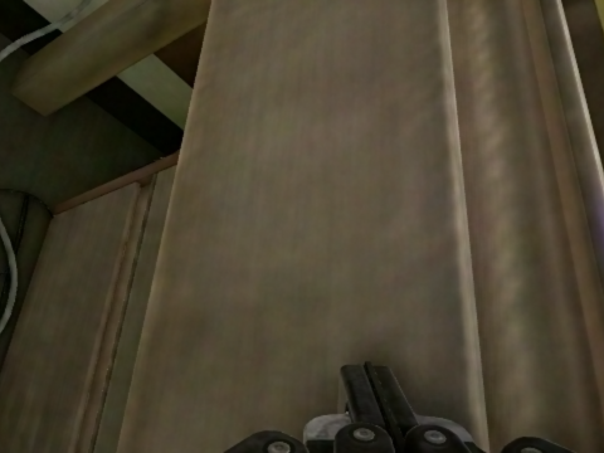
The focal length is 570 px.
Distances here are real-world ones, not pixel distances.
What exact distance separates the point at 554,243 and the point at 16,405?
66.6 cm

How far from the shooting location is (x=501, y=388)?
0.168 metres

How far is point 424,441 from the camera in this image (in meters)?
0.119

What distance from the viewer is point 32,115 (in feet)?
2.762

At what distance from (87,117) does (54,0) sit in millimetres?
203

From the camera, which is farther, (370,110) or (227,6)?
(227,6)

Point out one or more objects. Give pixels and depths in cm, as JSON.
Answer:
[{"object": "drawer", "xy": [74, 283], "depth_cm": 70.8}]

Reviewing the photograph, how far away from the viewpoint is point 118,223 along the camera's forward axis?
0.713 metres

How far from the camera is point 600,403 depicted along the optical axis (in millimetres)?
152

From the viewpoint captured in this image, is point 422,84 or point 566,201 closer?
point 566,201

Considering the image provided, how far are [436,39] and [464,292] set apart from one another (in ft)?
0.357

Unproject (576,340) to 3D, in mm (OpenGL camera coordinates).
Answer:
(76, -31, -163)

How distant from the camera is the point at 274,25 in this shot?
0.305m

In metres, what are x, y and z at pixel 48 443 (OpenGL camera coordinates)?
(-0.270, -0.231, -0.591)

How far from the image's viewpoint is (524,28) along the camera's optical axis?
0.225m

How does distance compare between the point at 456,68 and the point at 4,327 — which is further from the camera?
the point at 4,327

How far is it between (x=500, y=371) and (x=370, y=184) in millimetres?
79

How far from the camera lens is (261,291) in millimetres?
221
